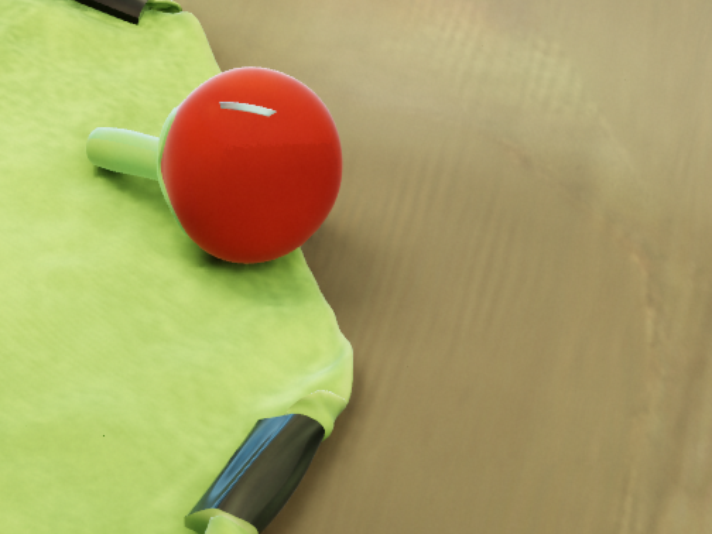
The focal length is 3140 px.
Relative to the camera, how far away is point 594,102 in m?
0.958

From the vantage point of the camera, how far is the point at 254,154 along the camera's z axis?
32.80 inches

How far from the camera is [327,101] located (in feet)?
3.075

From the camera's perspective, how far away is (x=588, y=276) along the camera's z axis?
2.909 ft

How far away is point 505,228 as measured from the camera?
2.950 feet

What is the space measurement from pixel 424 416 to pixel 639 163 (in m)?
0.145

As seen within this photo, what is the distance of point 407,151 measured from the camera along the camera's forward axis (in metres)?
0.922

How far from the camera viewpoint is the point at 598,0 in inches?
39.56

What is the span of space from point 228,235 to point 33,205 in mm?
63

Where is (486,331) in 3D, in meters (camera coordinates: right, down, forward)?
(0.036, 0.018, 0.860)

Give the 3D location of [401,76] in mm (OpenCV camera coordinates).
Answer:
(14, -58, 953)

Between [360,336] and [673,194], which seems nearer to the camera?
[360,336]

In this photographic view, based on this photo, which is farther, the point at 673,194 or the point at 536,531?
the point at 673,194

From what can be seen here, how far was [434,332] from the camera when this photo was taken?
85.6cm

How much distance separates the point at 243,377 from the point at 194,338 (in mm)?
20

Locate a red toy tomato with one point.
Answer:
(249, 178)

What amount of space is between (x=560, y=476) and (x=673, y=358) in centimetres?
6.5

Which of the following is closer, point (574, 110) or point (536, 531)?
point (536, 531)
